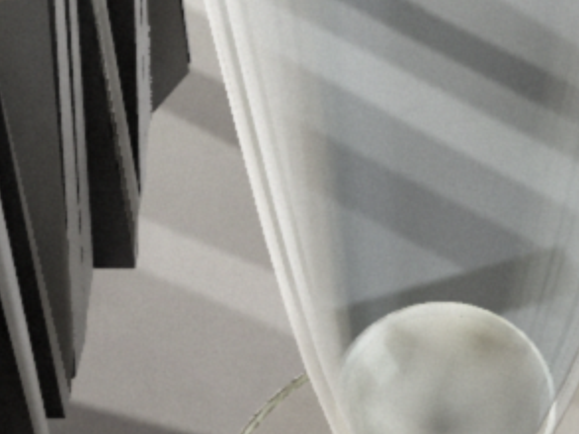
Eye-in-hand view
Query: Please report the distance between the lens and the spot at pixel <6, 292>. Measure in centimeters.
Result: 5.4 cm.
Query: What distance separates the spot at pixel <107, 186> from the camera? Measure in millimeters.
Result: 71 mm.
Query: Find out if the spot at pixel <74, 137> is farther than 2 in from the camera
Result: Yes.
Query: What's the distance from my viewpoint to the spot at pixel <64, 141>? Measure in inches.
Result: 2.4 in.
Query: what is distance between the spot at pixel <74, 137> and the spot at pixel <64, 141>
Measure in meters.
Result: 0.004 m.
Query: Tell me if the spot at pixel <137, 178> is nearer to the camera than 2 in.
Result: No.
